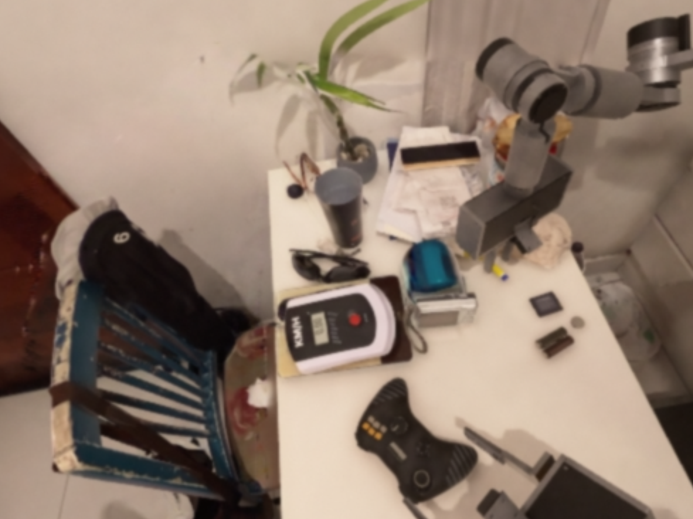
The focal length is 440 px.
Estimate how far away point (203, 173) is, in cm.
94.5
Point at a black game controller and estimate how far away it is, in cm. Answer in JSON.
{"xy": [430, 467], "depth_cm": 54.5}
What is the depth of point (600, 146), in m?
1.080
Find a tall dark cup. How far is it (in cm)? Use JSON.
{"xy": [333, 194], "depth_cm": 75.4}
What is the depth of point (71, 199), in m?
0.938
